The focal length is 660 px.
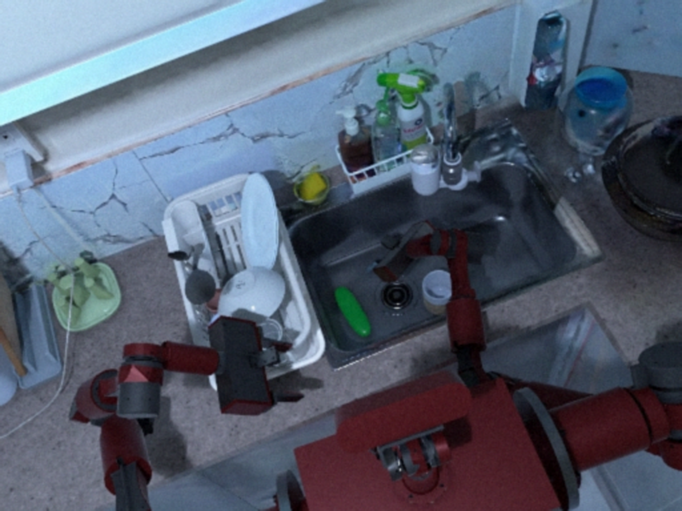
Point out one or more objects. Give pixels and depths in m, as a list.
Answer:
- white bowl [245, 289]: 1.282 m
- white wire caddy [389, 176]: 1.581 m
- tap fixture [453, 178]: 1.360 m
- blue-grey holder [31, 329]: 1.524 m

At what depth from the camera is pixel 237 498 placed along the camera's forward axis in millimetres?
1849

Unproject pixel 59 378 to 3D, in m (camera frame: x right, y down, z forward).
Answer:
(-0.626, 0.274, 1.467)

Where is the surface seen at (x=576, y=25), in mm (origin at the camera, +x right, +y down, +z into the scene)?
(502, -491, 1411)

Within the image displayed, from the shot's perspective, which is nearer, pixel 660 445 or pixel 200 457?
pixel 660 445

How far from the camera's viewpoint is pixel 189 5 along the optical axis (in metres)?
0.801

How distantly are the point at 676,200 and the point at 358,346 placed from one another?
2.557 ft

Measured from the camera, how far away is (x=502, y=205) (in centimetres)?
170.6

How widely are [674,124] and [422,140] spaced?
54.6cm

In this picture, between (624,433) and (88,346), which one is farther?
(88,346)

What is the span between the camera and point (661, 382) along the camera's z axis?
0.915 metres

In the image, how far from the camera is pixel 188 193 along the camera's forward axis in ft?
4.796

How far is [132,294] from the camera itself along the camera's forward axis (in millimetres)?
1547

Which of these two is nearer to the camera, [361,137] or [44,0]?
[44,0]

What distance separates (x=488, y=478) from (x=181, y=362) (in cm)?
48.0

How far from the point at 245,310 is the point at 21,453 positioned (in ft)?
1.947

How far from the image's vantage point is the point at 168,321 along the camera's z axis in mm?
1498

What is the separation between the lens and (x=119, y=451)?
106.3cm
